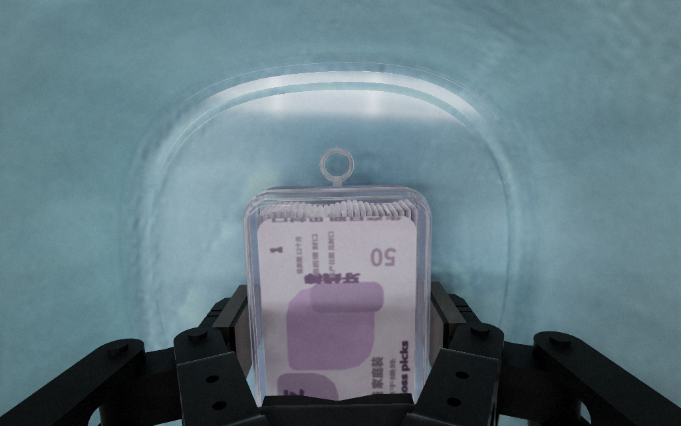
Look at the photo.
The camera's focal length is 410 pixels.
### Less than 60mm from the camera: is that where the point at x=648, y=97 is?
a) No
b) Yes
a

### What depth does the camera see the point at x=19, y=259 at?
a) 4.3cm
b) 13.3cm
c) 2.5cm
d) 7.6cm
b

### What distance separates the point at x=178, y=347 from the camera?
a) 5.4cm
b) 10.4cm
b

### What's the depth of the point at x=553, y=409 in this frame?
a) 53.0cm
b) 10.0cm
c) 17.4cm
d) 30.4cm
b

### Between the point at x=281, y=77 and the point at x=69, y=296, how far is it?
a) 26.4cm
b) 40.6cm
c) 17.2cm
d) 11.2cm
d

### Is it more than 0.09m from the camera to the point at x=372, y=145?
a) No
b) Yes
b

